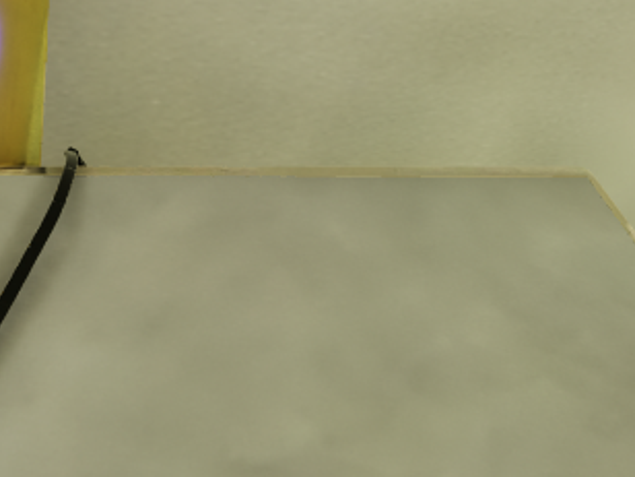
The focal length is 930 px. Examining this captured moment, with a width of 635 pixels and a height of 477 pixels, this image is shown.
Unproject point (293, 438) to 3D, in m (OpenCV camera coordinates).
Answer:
(-0.010, 0.089, 0.427)

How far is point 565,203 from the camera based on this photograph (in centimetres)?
60.7

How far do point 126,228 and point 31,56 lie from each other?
114mm

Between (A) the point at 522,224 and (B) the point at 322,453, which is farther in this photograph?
(A) the point at 522,224

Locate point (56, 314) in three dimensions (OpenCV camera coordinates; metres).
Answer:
(-0.124, 0.036, 0.451)

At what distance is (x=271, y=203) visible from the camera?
0.54 meters

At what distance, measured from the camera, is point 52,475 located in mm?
390

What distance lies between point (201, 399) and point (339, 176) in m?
0.19

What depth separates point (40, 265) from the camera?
1.546 feet

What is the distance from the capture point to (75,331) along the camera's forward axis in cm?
44.6

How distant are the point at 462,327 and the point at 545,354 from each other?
0.151 ft

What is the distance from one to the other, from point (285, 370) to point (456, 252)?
0.14 metres

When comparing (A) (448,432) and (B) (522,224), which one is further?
(B) (522,224)

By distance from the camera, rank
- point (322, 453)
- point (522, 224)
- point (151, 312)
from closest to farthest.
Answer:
1. point (322, 453)
2. point (151, 312)
3. point (522, 224)

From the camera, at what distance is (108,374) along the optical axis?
43.2 cm

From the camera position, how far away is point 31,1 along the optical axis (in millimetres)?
506

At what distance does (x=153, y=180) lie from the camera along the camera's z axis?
537 millimetres

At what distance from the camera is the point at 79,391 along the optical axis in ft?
1.38

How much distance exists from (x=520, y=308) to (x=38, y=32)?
1.022ft

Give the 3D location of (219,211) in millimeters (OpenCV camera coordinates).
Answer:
(-56, -16, 529)

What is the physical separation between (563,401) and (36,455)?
25.6 centimetres

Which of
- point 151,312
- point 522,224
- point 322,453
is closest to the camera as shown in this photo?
point 322,453
